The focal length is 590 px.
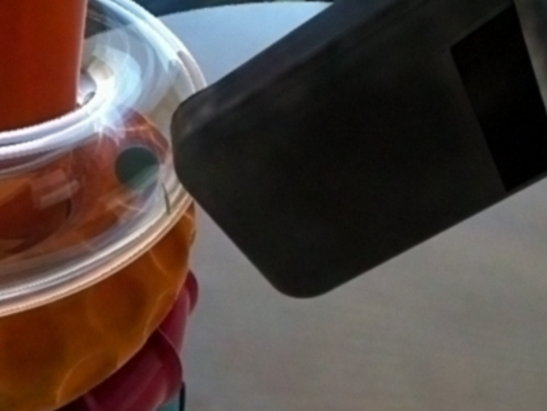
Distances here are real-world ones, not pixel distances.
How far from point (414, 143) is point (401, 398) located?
0.603 ft

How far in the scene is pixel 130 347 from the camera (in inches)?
3.39

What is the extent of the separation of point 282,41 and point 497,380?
21.9 cm

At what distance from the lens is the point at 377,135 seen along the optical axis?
4.5 centimetres

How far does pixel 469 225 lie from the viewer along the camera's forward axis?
12.25 inches

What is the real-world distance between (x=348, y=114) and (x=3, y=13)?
1.78 inches

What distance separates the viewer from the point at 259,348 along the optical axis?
0.212m

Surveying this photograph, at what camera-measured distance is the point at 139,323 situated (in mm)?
86

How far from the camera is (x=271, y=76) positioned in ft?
0.139

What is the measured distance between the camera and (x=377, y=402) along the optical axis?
20.8 cm

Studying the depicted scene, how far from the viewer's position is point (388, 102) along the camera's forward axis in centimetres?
4.3

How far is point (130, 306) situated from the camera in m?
0.086

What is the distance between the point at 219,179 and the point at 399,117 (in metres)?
0.014

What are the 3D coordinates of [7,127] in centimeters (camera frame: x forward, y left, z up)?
(7.6, 3.5, 1.0)

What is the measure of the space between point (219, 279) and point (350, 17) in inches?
7.79

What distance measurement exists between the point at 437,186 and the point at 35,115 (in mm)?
55

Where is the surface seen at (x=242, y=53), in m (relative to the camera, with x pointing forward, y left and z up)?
(0.410, 0.022, 0.106)

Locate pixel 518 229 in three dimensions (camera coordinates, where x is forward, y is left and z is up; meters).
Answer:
(0.321, -0.129, -0.012)
